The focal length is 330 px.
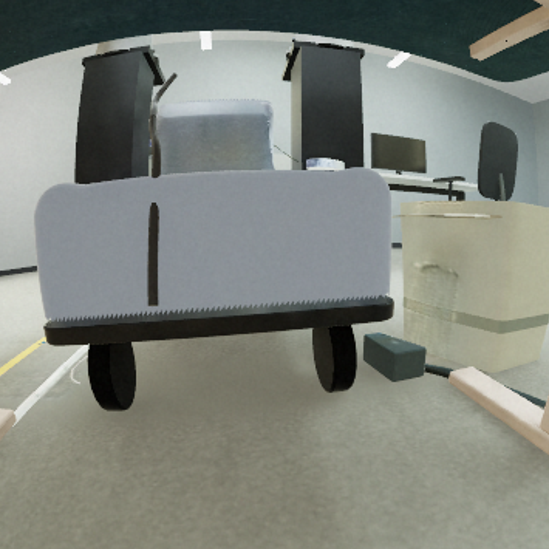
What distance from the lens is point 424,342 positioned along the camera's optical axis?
81.1 centimetres

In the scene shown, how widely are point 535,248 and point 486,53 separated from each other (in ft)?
1.456

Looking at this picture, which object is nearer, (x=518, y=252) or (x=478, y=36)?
(x=478, y=36)

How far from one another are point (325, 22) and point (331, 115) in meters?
0.215

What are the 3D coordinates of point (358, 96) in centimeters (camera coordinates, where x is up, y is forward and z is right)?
(40.8, 66.6, 17.6)

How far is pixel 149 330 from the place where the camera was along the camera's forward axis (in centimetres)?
47.3

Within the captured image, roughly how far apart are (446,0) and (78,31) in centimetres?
63.5

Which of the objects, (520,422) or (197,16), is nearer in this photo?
(520,422)

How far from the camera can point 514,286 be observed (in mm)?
596

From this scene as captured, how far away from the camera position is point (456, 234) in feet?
2.270

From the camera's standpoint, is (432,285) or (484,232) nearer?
(484,232)

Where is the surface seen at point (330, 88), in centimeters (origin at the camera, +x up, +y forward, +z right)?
(41.7, 65.8, 11.2)

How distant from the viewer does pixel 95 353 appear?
1.719 ft

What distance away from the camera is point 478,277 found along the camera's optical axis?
0.654 meters

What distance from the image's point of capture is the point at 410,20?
0.449 meters

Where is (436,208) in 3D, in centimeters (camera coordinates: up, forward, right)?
(16.9, 73.1, 39.0)

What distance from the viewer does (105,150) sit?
2.058 ft

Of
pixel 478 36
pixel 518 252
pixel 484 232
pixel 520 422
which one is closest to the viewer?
pixel 520 422

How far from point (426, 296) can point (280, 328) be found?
482mm

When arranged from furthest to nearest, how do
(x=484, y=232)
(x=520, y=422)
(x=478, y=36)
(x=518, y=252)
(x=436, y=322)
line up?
(x=436, y=322) → (x=484, y=232) → (x=518, y=252) → (x=478, y=36) → (x=520, y=422)

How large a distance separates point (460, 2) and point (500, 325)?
0.663m

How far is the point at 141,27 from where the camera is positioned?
46.8 centimetres

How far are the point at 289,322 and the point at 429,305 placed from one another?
1.541ft
